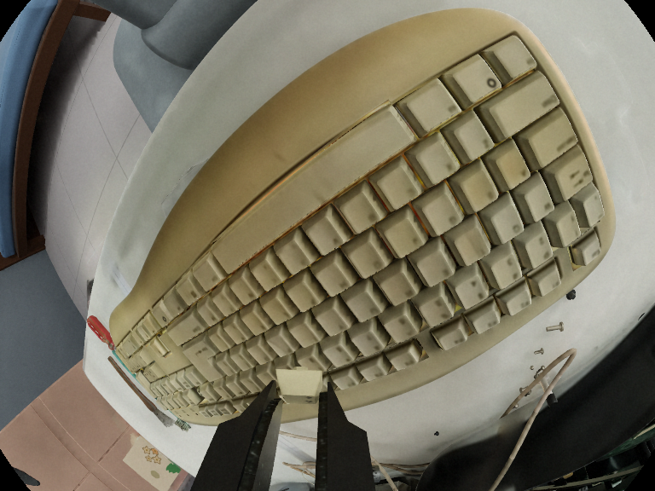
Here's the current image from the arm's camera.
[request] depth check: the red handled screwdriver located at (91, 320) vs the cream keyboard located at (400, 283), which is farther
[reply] It would be the red handled screwdriver.
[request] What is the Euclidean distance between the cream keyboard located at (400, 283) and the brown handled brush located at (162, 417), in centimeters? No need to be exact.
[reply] My estimate is 44 centimetres.
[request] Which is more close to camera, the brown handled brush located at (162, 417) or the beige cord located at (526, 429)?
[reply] Pretty sure it's the beige cord.
